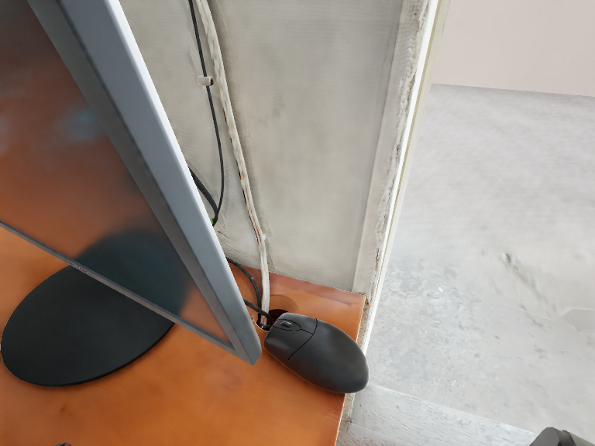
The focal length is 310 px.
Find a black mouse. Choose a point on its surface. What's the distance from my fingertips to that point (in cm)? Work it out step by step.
Where the fingertips would meet: pixel (297, 406), depth ~ 10.1 cm
Black mouse: pixel (311, 337), depth ~ 31.4 cm
Ahead = object depth - fingertip depth = 31.4 - 10.1 = 21.3 cm
Right of the fingertips ~ 1.4 cm
Down from the fingertips ~ 5.6 cm
Total distance = sqrt(ahead**2 + right**2 + down**2) = sqrt(21.3**2 + 1.4**2 + 5.6**2) = 22.1 cm
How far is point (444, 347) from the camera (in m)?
1.172
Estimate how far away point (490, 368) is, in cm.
110.7
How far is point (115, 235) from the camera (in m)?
0.197
